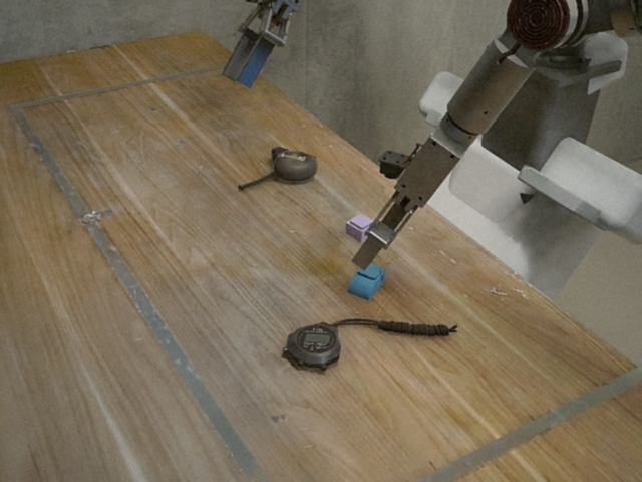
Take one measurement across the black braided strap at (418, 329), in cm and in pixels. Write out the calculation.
Real size: about 9.4 cm
Edge pixels: (378, 326), (456, 332)
Size in pixels = sqrt((456 - 378)^2 + (332 - 326)^2) = 78 px
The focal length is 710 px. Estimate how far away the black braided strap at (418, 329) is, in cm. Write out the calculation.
Distance from the camera = focal length * real size / size in pixels = 710 * 9.4 / 78 = 85.6 cm
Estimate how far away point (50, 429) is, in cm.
74.3
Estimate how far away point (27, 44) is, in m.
1.51
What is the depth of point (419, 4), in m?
2.01
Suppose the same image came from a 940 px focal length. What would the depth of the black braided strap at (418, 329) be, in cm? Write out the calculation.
Distance from the camera = focal length * real size / size in pixels = 940 * 9.4 / 78 = 113.3 cm
